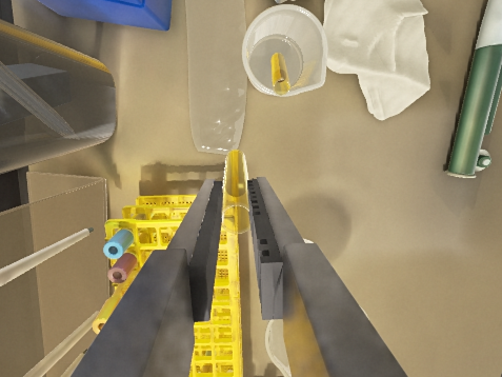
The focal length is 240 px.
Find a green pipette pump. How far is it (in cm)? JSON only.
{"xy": [474, 119], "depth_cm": 22.5}
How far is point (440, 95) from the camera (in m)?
0.240
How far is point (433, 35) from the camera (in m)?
0.229
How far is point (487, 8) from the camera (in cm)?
21.5
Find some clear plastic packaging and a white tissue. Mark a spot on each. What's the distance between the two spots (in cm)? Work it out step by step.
Clear plastic packaging: at (219, 15), depth: about 22.5 cm
White tissue: at (363, 46), depth: about 22.4 cm
Offset across the image: about 13.8 cm
Depth offset = 22.5 - 22.4 = 0.1 cm
Distance = sqrt(offset across the image^2 + depth offset^2) = sqrt(13.8^2 + 0.1^2) = 13.8 cm
